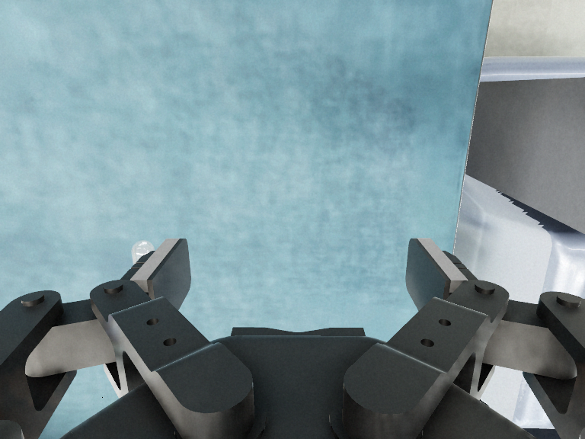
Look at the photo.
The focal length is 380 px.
**Question:** Quick one: depth of the spot at pixel (x=348, y=187)? (in m) Format: JSON
**Answer:** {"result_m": 0.340}

**Question:** How far is the spot at pixel (x=0, y=197) from where the picture was taken? (in m) Format: JSON
**Answer:** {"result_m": 0.347}

**Question:** Say the depth of the spot at pixel (x=464, y=111). (in m) Format: JSON
**Answer:** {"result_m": 0.319}

**Question:** Report the depth difference of the spot at pixel (x=107, y=84) with respect to the spot at pixel (x=537, y=387). (in m) Format: JSON
**Answer:** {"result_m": 0.217}

**Question:** Along the viewing direction, how far away is the spot at pixel (x=164, y=371)? (in m) Format: JSON
**Answer:** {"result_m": 0.063}

**Question:** What's the distance from my viewpoint to the spot at pixel (x=187, y=364)? (in m) Format: JSON
**Answer:** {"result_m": 0.065}

**Question:** I want to know how far the spot at pixel (x=107, y=84) is from the spot at pixel (x=537, y=387). (in m) Format: JSON
**Answer:** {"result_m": 0.342}

